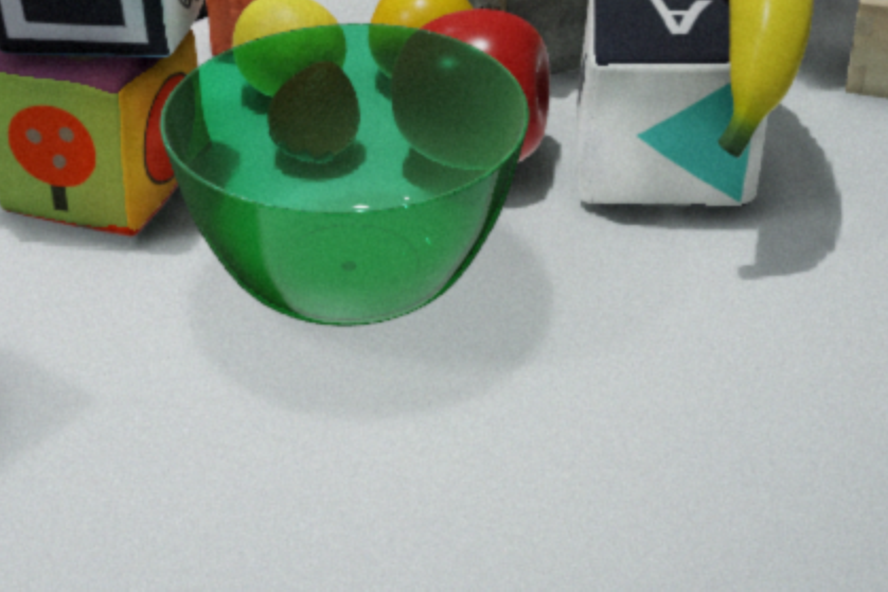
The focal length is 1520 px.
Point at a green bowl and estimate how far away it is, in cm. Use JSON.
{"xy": [297, 172], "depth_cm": 70.0}
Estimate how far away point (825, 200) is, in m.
0.711
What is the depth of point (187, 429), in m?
0.586
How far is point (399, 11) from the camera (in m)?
0.777
